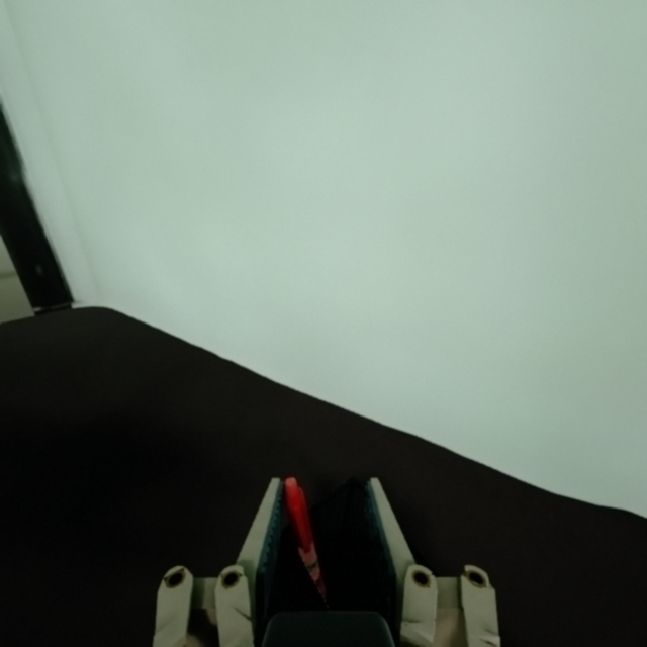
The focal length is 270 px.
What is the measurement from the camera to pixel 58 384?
15.47 inches

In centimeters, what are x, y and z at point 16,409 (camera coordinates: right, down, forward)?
(-39.5, 11.1, 34.8)

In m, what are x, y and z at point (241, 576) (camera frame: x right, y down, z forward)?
(-0.028, 0.085, 0.091)

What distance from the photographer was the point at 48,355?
17.72 inches

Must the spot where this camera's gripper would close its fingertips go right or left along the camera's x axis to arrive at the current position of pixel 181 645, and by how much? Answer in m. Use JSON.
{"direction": "left", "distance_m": 0.039}

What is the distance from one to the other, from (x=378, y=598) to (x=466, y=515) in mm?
123

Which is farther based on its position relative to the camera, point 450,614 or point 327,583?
point 327,583

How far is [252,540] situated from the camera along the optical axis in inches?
4.39

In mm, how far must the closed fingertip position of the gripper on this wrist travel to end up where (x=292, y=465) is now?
174

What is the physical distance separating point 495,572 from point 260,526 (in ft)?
0.823

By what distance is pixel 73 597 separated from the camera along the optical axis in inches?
7.95

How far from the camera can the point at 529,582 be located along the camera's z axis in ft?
0.764

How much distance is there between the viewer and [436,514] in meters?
0.277

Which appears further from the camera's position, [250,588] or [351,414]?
[351,414]

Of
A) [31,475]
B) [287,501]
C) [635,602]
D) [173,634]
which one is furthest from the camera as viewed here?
[31,475]

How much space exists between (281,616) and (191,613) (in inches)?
2.28

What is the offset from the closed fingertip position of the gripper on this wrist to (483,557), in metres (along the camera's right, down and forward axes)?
(0.145, 0.116, 0.093)

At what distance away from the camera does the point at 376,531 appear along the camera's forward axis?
120 millimetres

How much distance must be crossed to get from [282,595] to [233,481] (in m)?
0.115

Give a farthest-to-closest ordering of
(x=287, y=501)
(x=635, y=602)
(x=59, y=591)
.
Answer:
1. (x=635, y=602)
2. (x=59, y=591)
3. (x=287, y=501)

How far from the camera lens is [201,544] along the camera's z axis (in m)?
0.238

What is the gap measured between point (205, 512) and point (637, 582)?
1.295ft

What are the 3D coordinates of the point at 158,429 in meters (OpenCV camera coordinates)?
(-0.208, 0.133, 0.340)

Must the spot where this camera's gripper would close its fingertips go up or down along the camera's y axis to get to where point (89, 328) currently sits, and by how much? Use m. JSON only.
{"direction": "up", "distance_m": 0.089}

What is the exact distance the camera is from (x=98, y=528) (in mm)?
242

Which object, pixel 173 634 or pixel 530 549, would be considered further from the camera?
pixel 530 549

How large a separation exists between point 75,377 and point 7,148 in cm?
43.9
